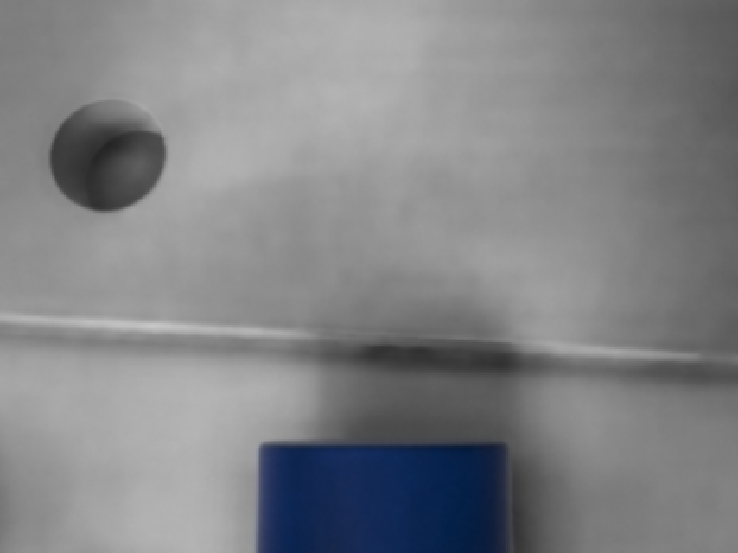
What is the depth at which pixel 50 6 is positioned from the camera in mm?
129

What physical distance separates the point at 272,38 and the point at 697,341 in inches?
2.96

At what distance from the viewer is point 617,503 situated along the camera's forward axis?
0.13 metres

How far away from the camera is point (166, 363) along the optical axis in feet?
0.44

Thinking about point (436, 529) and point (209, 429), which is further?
point (209, 429)

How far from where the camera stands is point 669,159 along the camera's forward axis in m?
0.12

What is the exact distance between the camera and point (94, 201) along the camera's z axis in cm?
13.8

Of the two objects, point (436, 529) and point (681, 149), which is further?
point (681, 149)

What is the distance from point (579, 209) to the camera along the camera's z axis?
0.394ft

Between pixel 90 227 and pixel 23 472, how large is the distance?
4.0cm

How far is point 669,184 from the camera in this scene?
4.73 inches

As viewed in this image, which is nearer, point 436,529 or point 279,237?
point 436,529

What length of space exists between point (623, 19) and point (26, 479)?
11.4 cm

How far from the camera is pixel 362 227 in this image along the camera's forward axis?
12.1 centimetres

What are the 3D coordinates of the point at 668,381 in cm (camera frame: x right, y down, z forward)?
(4.6, 1.6, 12.9)

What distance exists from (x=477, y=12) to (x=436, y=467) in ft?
0.22

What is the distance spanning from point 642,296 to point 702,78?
34 millimetres

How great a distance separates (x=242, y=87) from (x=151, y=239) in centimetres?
2.6

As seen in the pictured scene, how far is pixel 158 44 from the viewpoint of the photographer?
0.13m

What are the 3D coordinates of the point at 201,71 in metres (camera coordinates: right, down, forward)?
(-0.025, -0.030, 0.126)

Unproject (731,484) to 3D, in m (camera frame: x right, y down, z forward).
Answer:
(0.054, 0.031, 0.126)
